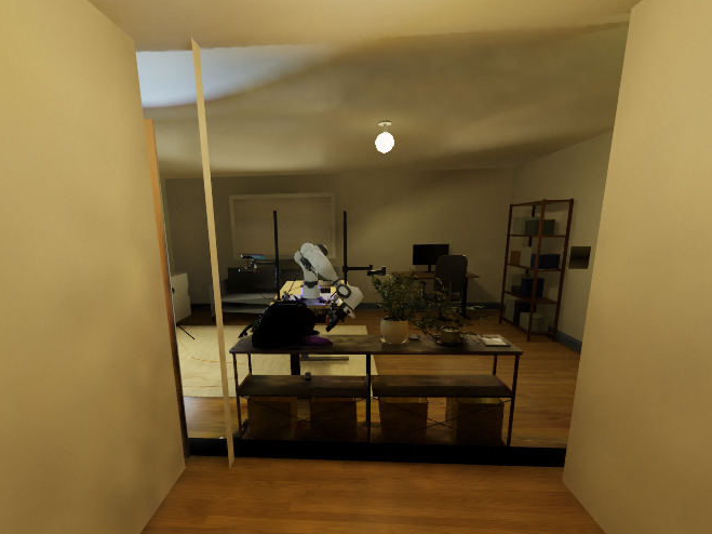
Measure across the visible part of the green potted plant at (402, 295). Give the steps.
Actual size ≈ 38.8 cm
Edge pixels: (399, 271), (408, 331)
Size in pixels = √((408 − 399)² + (331 − 271)²) = 61 px
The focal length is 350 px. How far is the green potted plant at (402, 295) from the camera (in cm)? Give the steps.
Depth = focal length × actual size / size in pixels = 350 × 38.8 / 61 = 222.6 cm
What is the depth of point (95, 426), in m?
1.496
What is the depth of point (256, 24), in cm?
164.9
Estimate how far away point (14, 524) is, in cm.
113.6
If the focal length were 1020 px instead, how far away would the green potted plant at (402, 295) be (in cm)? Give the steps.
Depth = focal length × actual size / size in pixels = 1020 × 38.8 / 61 = 648.8 cm
